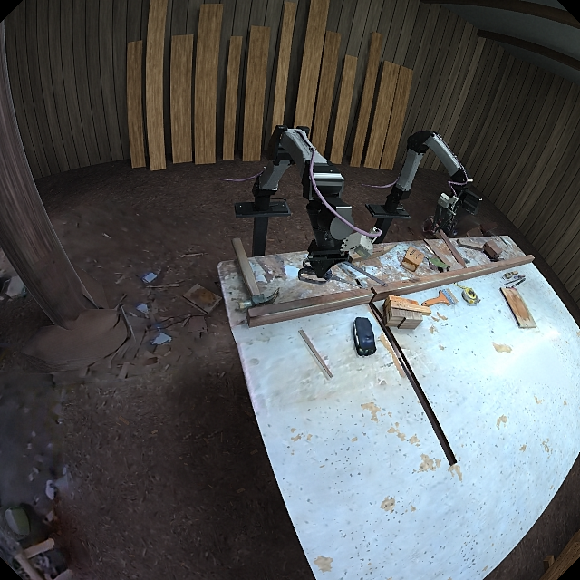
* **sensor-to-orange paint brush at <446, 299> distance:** 89.0 cm
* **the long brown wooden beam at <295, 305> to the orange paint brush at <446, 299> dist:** 58.3 cm
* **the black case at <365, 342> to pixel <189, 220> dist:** 196.1 cm
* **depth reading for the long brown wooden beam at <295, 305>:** 73.4 cm
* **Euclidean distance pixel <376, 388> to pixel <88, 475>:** 142.4 cm
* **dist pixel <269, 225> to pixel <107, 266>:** 137.3 cm
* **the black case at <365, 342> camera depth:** 71.9 cm
